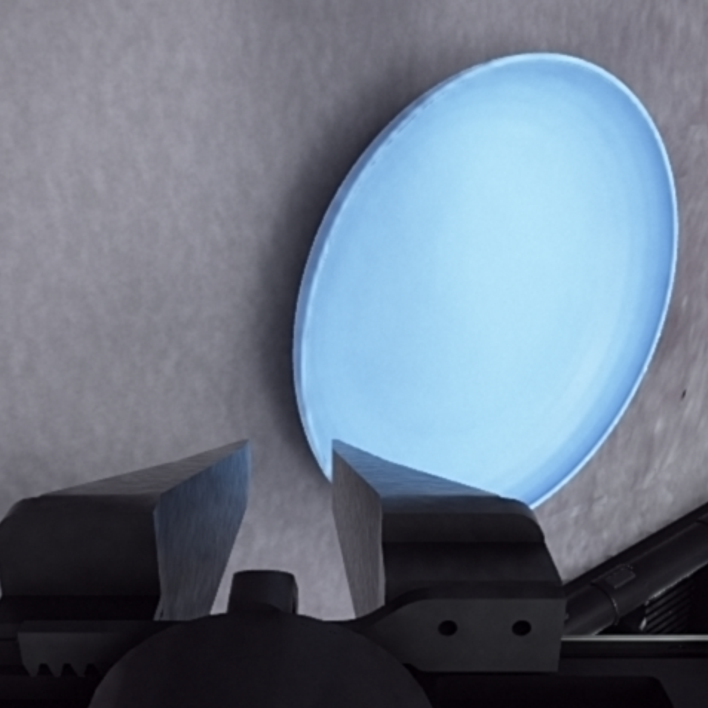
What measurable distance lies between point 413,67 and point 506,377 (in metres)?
0.148

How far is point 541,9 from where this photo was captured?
1.023ft

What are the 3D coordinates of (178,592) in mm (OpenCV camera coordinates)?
(-35, 47, 152)

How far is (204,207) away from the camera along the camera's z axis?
10.19 inches

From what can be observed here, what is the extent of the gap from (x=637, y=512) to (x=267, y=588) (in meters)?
0.412

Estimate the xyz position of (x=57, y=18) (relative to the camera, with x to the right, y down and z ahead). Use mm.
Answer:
(-85, -96, 216)

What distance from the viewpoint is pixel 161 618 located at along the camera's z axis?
139mm

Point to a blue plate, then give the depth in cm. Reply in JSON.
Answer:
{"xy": [484, 346], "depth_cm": 34.7}

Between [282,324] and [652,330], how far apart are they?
18.9cm

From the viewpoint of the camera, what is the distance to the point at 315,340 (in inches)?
11.36

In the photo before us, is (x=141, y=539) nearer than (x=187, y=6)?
Yes

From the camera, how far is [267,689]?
0.100m

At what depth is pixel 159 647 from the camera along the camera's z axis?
111 mm

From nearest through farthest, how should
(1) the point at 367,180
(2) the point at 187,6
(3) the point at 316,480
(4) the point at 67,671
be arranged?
(4) the point at 67,671 < (2) the point at 187,6 < (1) the point at 367,180 < (3) the point at 316,480

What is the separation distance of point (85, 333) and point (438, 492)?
153 millimetres

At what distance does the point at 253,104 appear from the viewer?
0.843 ft

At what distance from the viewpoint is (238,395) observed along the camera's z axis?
0.291 m

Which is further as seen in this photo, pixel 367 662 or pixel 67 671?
pixel 67 671
